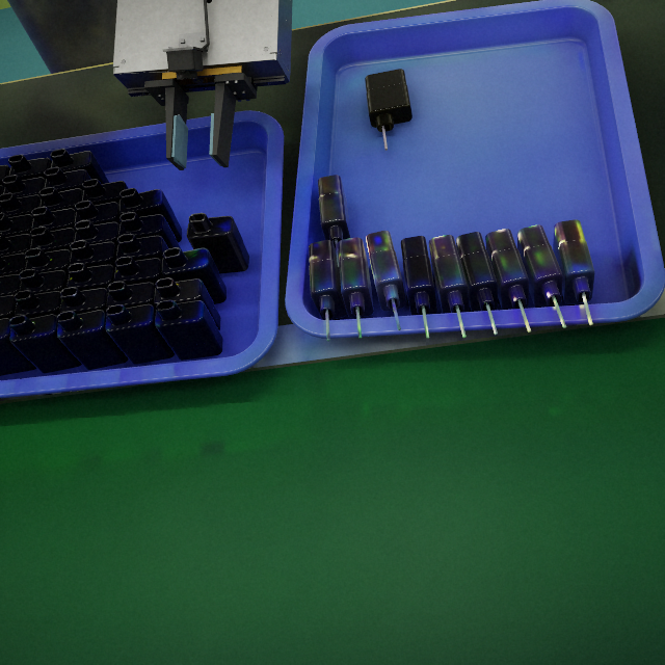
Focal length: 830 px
Q1. What depth does the camera see the spot at pixel (106, 140) at?
A1. 87.0 cm.

Q2. Where along the depth axis is the black rectangular case at (207, 235), counting from the camera?
A2. 74.1 cm.

Q3. Give me the depth of the spot at pixel (126, 354).
A3. 73.7 cm.

Q4. For the spot at pixel (325, 248) and the spot at pixel (554, 77), which is farther from the camera?
A4. The spot at pixel (554, 77).

Q5. So how far away from us is the spot at pixel (167, 314) in this picture?
A5. 69.1 cm.

Q6. From this vantage point, how far off is the spot at pixel (10, 312)?
A6. 73.7 cm.

Q7. Where along the depth axis is the spot at pixel (266, 17), counting from the camera?
A7. 71.0 cm.

